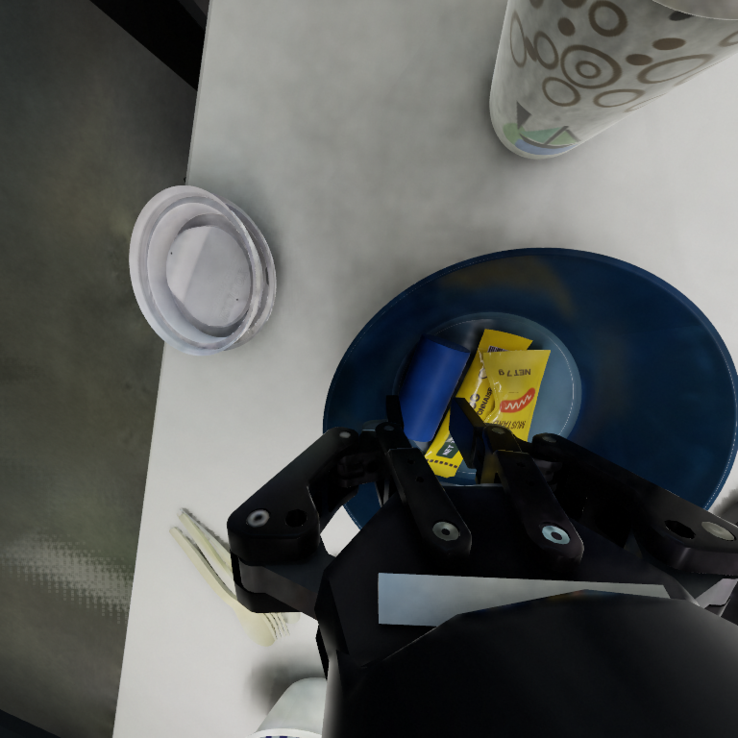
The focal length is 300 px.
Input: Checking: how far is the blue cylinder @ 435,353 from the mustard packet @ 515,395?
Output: 6.0 centimetres
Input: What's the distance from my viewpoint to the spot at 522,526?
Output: 7.4 centimetres
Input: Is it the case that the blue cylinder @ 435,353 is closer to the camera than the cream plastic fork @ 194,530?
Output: yes
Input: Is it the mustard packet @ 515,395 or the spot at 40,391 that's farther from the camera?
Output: the spot at 40,391
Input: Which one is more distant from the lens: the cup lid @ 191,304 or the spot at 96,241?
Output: the spot at 96,241
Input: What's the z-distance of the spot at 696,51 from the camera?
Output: 7.0 centimetres
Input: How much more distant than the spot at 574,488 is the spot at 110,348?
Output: 114.4 centimetres
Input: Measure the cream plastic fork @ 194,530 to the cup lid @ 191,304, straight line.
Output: 20.3 centimetres
